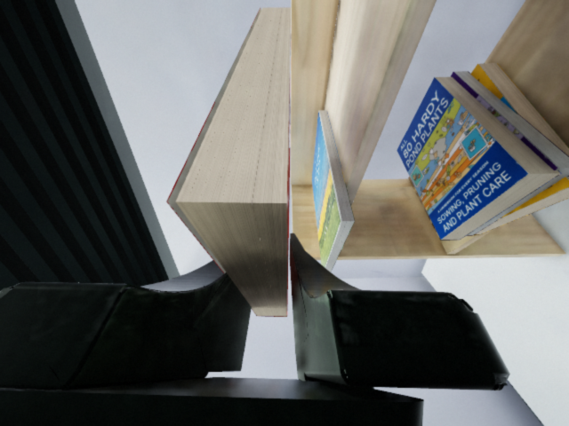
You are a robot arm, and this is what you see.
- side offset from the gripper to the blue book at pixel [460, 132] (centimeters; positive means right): +22
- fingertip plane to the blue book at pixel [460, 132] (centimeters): 16
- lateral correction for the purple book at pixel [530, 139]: right
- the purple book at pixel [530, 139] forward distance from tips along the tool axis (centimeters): 11
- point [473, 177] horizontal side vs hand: right
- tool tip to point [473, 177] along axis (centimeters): 10
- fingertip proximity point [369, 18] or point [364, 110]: point [364, 110]
